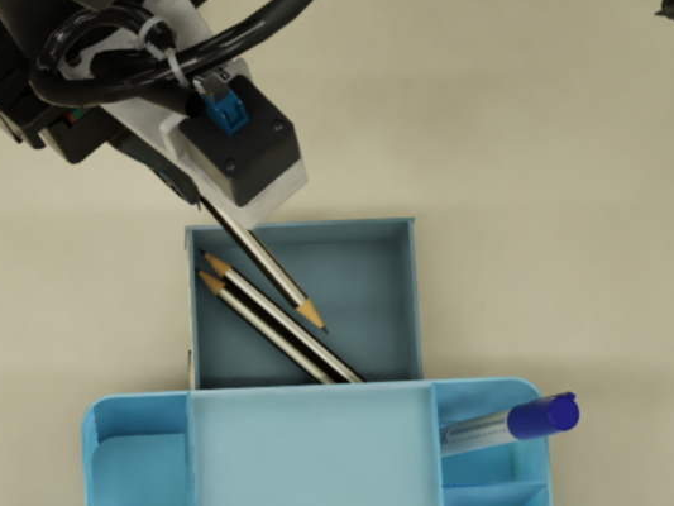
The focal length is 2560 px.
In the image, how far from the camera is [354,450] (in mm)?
1084

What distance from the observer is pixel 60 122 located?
2.997 ft

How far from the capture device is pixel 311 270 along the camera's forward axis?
1.140 m

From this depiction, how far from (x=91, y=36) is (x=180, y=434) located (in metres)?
0.305

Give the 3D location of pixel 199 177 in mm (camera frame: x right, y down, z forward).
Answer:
(-48, -26, 889)

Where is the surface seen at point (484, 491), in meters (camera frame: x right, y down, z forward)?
(0.063, 0.102, 1.090)

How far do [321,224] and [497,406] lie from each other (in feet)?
0.393

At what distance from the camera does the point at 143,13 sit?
885mm

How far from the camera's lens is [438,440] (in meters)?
1.079

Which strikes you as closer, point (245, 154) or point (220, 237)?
point (245, 154)

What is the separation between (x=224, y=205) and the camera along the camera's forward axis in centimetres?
89.6

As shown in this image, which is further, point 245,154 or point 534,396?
point 534,396

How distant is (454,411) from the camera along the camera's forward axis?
1156mm

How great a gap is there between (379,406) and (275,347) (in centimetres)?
6.4

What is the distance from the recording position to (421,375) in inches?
43.17

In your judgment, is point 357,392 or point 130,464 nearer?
point 357,392

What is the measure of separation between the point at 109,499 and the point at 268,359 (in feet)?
0.337
